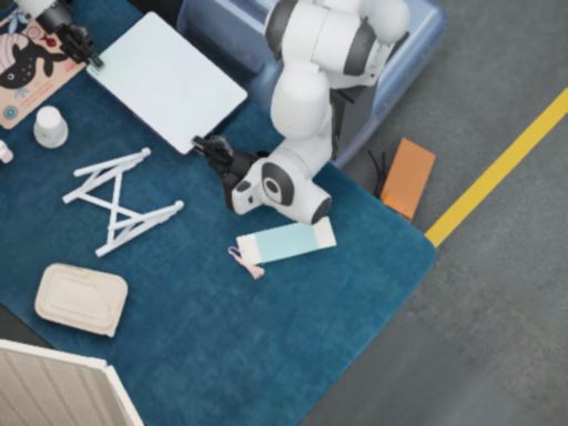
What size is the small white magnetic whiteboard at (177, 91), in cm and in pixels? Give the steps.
True span: about 29.6 cm
Endpoints: (116, 38), (217, 126)
Span in the image = sqrt((217 - 116)^2 + (126 - 38)^2) = 134 px
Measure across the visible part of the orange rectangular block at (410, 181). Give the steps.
True span: about 9.7 cm
Endpoints: (388, 173), (424, 187)
Span in the image = sqrt((424 - 388)^2 + (187 - 173)^2) = 39 px
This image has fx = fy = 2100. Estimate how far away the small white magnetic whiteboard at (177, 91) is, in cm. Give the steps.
Depth = focal length * true span / span in the image = 2100 * 29.6 / 134 = 463.9 cm
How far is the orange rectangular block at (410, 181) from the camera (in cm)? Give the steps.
Depth = focal length * true span / span in the image = 2100 * 9.7 / 39 = 522.3 cm
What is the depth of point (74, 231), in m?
4.52
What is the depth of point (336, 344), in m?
4.47
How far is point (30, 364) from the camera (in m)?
3.61
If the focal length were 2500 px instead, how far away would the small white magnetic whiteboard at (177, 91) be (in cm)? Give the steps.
Depth = focal length * true span / span in the image = 2500 * 29.6 / 134 = 552.2 cm
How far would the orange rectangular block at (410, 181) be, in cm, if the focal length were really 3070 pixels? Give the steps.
Depth = focal length * true span / span in the image = 3070 * 9.7 / 39 = 763.6 cm
